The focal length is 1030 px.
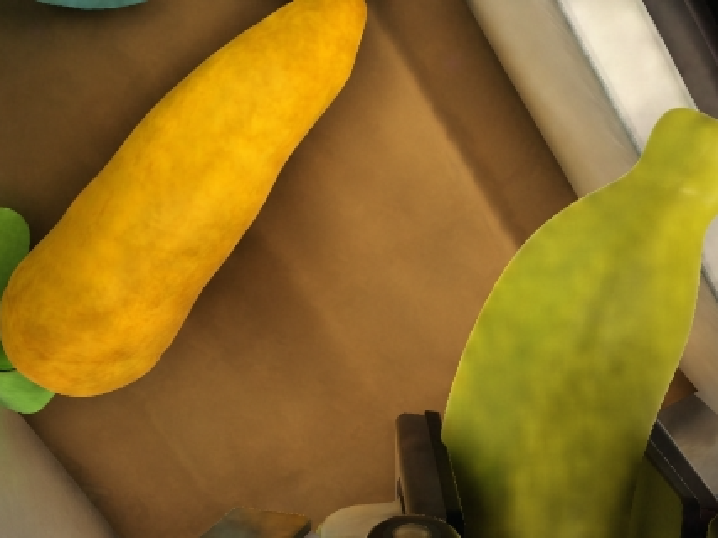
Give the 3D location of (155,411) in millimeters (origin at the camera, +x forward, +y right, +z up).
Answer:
(264, -52, -37)

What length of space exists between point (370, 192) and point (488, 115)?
3.3 cm

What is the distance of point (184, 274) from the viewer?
21.3 centimetres

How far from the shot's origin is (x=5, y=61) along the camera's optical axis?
22.8cm

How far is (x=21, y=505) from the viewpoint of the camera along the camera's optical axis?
0.24 metres

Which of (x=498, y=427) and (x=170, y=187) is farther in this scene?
(x=170, y=187)

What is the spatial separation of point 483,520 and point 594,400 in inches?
0.96

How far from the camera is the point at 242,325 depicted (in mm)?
252

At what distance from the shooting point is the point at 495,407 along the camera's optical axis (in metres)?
0.14

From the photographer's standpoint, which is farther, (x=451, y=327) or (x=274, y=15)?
(x=451, y=327)

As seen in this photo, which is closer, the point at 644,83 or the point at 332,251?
the point at 644,83

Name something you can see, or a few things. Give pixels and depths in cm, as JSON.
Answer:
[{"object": "carrot toy", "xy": [195, 157], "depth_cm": 20.7}]

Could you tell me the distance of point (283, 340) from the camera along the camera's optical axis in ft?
0.83

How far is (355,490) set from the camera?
0.27 meters

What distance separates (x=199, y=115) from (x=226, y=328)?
6.4cm

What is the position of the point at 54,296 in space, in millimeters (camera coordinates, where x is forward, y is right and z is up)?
(212, -63, -6)

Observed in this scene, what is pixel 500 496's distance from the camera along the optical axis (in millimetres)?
143

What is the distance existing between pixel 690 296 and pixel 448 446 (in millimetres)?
41
